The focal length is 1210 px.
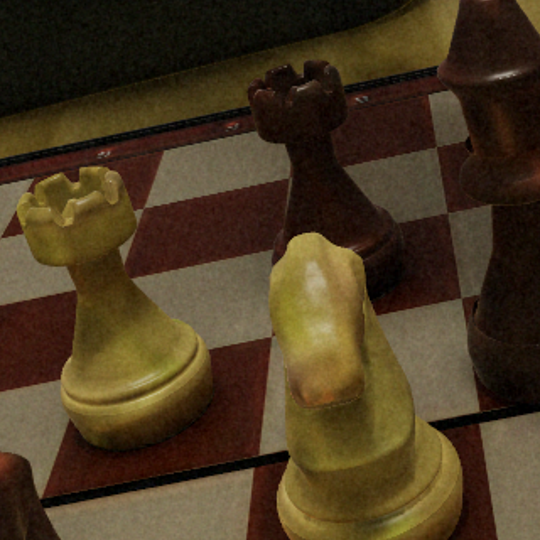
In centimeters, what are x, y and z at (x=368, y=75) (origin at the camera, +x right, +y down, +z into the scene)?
(3.3, -6.5, 40.2)

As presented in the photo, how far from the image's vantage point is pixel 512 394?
183 millimetres

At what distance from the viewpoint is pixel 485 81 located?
0.529 ft

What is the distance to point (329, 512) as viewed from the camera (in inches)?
6.23

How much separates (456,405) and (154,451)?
4.9 centimetres

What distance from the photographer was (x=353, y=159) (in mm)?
282

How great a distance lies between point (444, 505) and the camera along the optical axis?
0.523 ft

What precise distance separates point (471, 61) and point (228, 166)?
5.51 inches

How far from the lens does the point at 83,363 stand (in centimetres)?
20.0

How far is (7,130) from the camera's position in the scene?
1.455 ft

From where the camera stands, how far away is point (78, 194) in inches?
7.81

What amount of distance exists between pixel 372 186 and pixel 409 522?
0.396 ft

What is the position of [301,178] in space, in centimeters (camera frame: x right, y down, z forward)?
(0.6, -1.7, 21.8)

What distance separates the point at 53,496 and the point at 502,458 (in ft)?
0.23

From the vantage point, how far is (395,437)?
154 mm

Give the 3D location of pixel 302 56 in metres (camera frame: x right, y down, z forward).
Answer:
(0.012, -0.077, 0.435)
